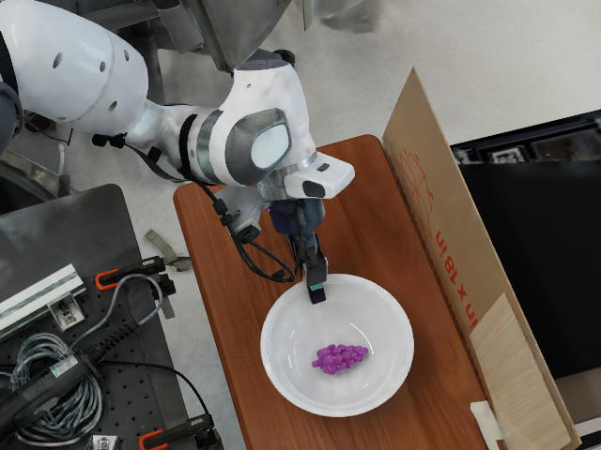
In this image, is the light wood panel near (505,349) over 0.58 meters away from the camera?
Yes.
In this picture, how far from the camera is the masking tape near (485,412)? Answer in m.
1.44 meters.
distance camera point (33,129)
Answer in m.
2.49 meters.
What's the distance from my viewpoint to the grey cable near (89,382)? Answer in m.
1.49 meters.
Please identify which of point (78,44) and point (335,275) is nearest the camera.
Point (78,44).
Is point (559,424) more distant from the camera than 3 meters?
No.
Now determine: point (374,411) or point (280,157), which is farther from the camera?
Point (374,411).
